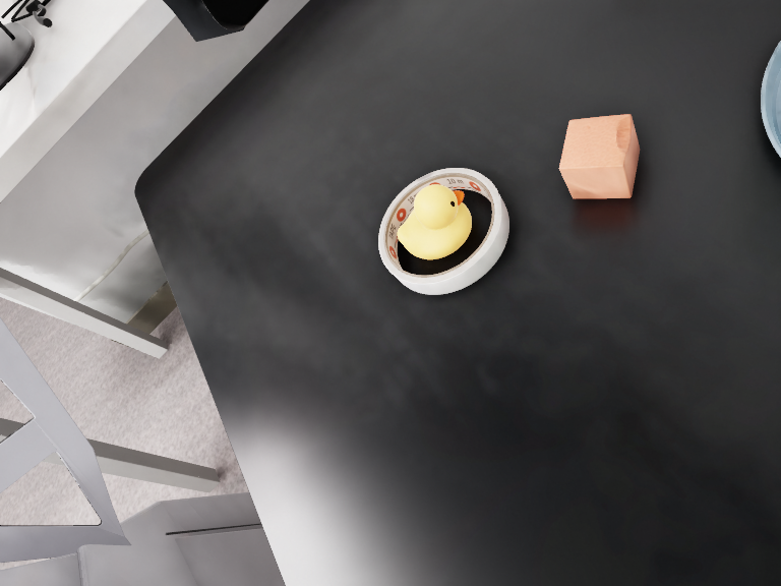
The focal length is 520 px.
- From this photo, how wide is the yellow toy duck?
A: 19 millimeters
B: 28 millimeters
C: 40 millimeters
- C
